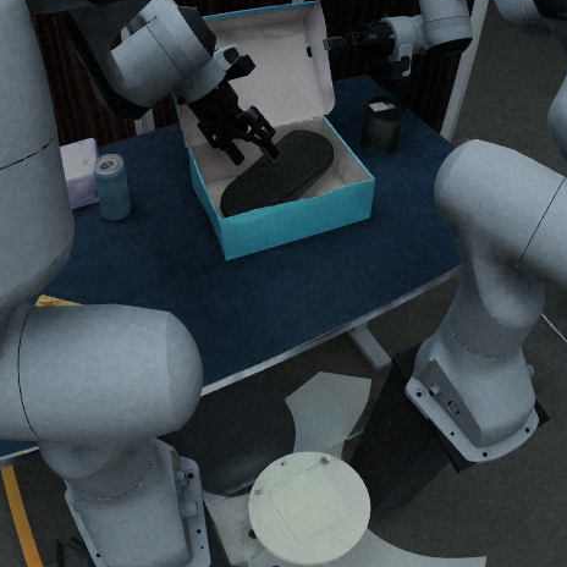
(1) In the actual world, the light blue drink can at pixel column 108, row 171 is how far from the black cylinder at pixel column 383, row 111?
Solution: 55.8 cm
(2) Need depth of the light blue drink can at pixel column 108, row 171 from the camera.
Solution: 86.2 cm
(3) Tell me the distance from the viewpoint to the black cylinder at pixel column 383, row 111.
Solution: 102.1 cm
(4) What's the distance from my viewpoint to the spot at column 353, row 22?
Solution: 137.0 cm
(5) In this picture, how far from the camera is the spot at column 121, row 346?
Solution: 35.7 cm
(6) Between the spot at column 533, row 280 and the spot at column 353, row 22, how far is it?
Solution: 109.1 cm
